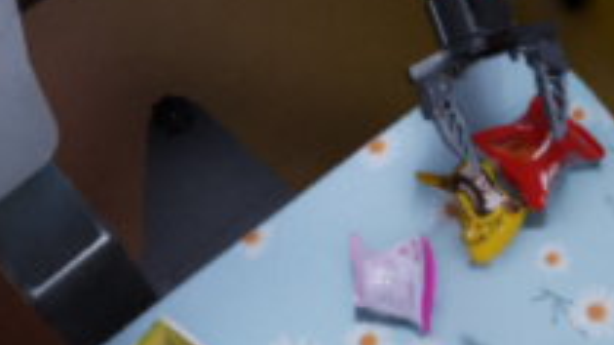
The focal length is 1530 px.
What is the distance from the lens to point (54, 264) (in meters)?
1.68

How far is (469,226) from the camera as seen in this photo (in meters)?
1.60

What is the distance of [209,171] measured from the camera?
93.57 inches

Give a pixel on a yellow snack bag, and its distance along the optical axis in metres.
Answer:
(480, 197), 1.599 metres

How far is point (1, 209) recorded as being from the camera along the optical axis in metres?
1.54

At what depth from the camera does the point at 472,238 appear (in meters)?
1.60

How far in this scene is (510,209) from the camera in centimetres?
159.5
